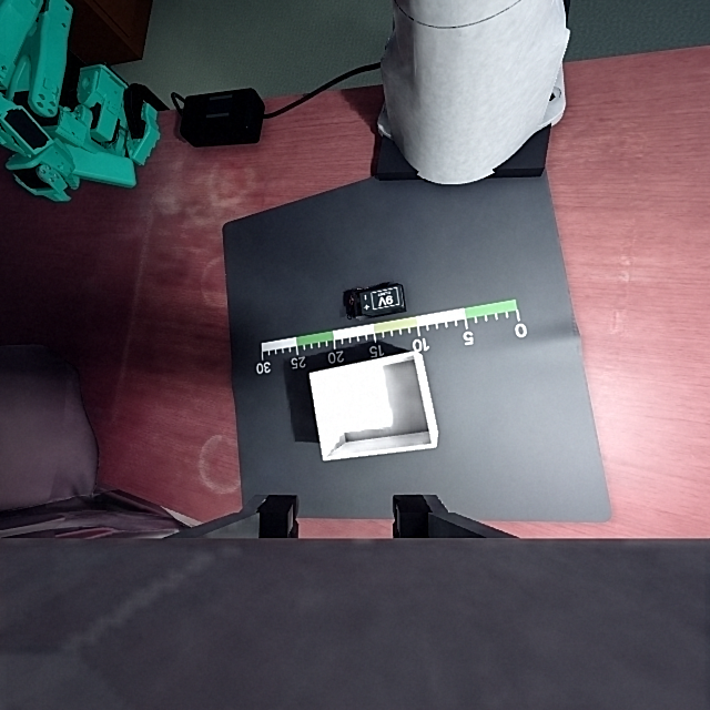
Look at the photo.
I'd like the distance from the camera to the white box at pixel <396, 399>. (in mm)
Roughly 334 mm
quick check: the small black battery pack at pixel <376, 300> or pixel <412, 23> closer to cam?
Pixel <412, 23>
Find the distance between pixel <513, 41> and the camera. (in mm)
Roughly 204 mm
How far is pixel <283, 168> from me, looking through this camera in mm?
Roughly 402 mm
